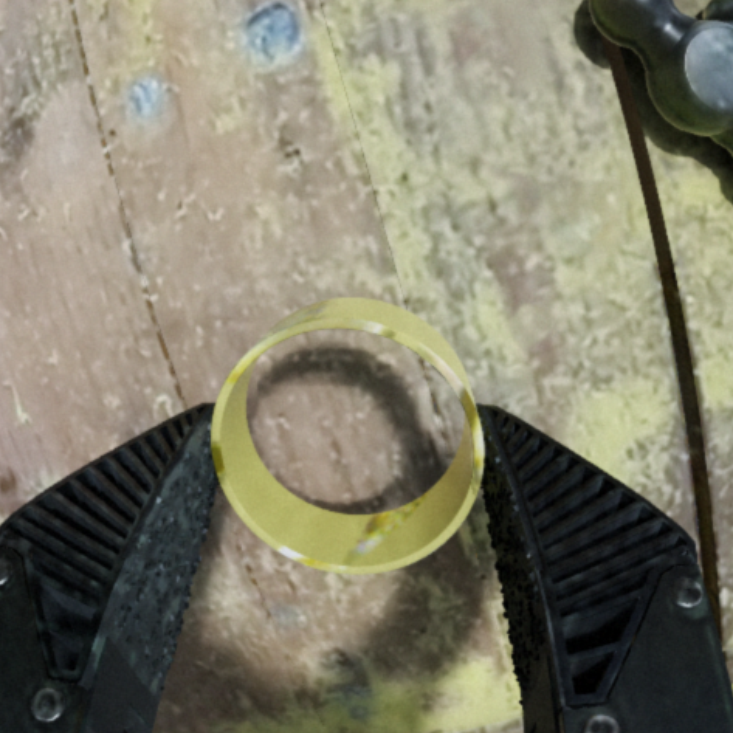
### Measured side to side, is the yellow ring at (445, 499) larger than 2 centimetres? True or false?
True

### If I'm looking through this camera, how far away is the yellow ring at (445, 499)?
About 13.4 centimetres

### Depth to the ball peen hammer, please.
About 16.0 centimetres

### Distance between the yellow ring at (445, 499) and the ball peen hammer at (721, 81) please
About 12.9 centimetres

